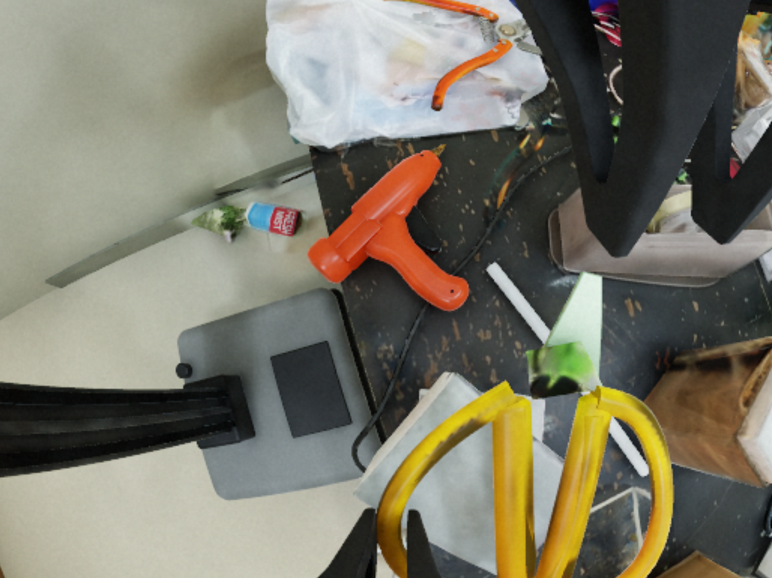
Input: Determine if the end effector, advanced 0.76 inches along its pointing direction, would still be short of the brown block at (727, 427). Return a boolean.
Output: True
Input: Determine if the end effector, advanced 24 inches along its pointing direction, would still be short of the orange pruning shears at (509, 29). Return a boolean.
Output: False
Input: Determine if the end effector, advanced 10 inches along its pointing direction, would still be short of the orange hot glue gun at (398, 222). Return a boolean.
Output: False
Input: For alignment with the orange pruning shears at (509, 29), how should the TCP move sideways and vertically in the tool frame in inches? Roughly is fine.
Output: 4 inches right and 11 inches up
